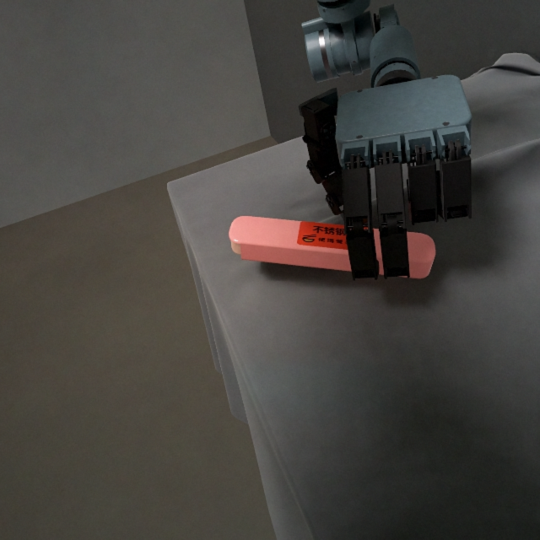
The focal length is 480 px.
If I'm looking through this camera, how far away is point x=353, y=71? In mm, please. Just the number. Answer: 572
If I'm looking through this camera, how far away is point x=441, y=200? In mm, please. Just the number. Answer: 396
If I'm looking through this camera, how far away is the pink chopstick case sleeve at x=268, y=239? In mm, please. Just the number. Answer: 453
